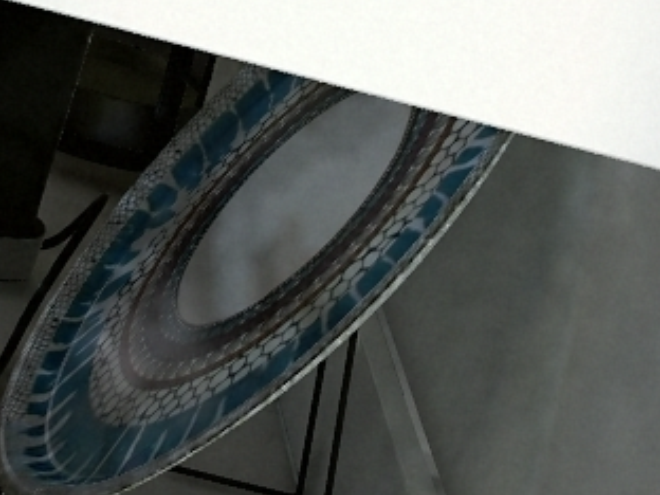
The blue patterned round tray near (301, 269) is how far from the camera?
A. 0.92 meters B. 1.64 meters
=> B
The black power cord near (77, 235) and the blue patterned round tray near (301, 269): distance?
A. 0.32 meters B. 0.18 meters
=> A
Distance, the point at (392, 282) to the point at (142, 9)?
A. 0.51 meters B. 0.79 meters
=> B
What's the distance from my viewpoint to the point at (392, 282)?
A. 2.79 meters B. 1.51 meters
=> B
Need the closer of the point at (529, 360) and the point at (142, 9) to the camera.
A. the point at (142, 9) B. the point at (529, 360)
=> A
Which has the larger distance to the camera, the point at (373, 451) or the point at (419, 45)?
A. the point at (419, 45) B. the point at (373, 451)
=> B
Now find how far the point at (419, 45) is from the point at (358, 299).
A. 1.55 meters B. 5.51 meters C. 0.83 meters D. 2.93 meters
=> C
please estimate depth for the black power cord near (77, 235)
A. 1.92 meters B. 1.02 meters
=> A
